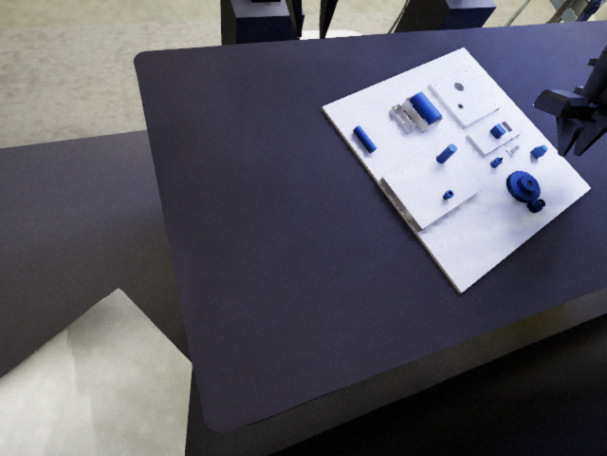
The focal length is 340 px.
the large blue cylinder @ (424, 109) z-depth - 61.0 cm
range the large blue cylinder @ (424, 109) to the large blue gear @ (514, 182) - 20.8 cm
measured distance the spot at pixel (464, 322) to the white task board @ (413, 145) - 30.7 cm
range the spot at pixel (400, 212) to the spot at pixel (561, 131) - 29.8 cm
measured depth of the white task board @ (413, 145) - 61.2 cm
